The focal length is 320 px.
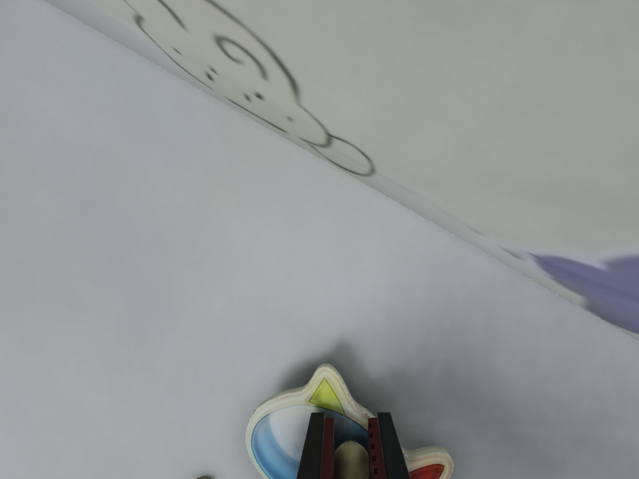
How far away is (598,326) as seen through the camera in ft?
0.436

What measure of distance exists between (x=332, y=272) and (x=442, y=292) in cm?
5.1

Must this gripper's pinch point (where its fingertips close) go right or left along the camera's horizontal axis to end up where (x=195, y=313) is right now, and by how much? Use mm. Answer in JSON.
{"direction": "left", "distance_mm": 66}

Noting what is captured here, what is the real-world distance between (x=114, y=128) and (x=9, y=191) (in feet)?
0.186

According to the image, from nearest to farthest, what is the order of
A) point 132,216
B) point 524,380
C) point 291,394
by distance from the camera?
point 291,394, point 524,380, point 132,216

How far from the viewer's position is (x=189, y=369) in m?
0.147

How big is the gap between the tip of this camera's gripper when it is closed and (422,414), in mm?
48

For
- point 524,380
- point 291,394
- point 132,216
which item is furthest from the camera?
point 132,216

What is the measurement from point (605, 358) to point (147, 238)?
0.214 metres

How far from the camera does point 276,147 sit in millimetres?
152

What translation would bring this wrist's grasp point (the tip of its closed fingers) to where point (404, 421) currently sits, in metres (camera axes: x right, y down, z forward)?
(0.027, 0.011, 0.033)

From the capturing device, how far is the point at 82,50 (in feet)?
0.541

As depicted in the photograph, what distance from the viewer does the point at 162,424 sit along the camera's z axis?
0.477 ft

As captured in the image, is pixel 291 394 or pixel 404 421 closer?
pixel 291 394

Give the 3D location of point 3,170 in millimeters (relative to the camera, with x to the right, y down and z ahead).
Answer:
(-149, -33, 162)

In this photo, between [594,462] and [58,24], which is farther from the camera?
[58,24]

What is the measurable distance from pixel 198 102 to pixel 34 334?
13.0cm

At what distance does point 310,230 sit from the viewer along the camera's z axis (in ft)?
0.484

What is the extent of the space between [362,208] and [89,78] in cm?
14.7

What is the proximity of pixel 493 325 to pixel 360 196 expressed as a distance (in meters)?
0.084

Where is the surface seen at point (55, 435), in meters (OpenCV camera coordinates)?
(-0.115, 0.086, 0.149)

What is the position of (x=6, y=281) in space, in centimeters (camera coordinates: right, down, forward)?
(-14.3, 2.0, 15.7)

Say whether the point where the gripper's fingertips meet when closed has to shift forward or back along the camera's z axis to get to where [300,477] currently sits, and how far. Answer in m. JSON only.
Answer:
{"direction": "back", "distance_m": 0.021}

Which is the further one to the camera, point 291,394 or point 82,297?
point 82,297

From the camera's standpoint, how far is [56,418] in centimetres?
15.0

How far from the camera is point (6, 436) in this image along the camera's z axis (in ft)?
0.495

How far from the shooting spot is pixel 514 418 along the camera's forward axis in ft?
0.435
